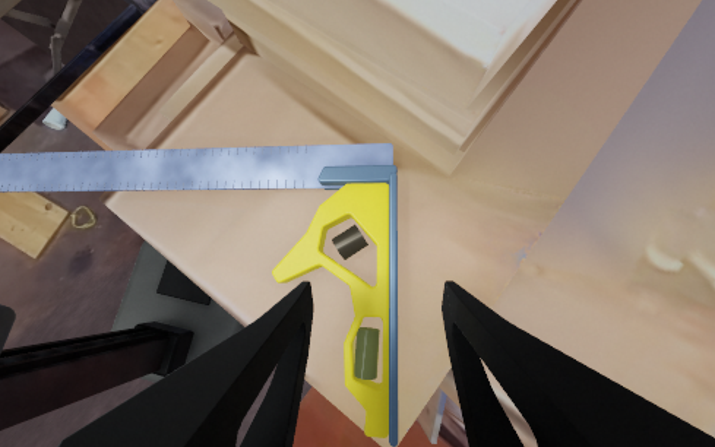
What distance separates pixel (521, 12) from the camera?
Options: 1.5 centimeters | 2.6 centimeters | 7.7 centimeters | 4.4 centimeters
7.7 centimeters

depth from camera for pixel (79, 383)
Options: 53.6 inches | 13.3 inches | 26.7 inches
26.7 inches

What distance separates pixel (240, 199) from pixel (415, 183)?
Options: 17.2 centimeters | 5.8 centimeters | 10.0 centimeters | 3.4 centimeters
10.0 centimeters

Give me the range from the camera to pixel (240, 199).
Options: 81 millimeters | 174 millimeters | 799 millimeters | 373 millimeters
174 millimeters

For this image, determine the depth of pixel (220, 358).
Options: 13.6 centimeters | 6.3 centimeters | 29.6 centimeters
6.3 centimeters

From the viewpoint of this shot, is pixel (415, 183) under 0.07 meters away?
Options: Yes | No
No

